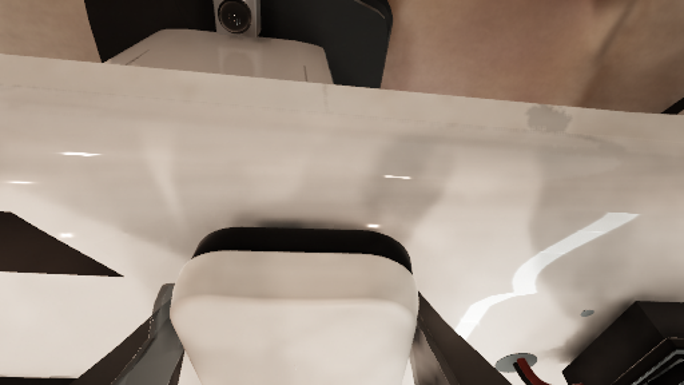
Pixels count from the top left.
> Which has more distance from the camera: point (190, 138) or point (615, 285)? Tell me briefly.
For point (615, 285) versus point (190, 138), the deeper object is point (615, 285).
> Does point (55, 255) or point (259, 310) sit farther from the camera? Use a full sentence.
Between point (55, 255) and point (259, 310), the one lying at greater depth is point (55, 255).
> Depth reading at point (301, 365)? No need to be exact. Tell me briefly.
The distance from the camera to point (301, 365) is 0.09 m.
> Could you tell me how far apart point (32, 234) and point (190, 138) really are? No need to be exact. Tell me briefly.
As the crow flies, point (32, 234) to point (190, 138) is 0.06 m.
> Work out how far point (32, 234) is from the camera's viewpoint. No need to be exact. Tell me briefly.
The depth at point (32, 234) is 0.11 m.
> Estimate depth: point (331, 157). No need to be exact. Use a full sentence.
In this image, the depth of point (331, 157) is roughly 0.10 m.
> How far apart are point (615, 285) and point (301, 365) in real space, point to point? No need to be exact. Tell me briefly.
distance from point (615, 285) to point (301, 365) is roughly 0.12 m
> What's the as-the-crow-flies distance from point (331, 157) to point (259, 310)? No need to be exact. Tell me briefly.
Between point (331, 157) and point (259, 310), the distance is 0.05 m.
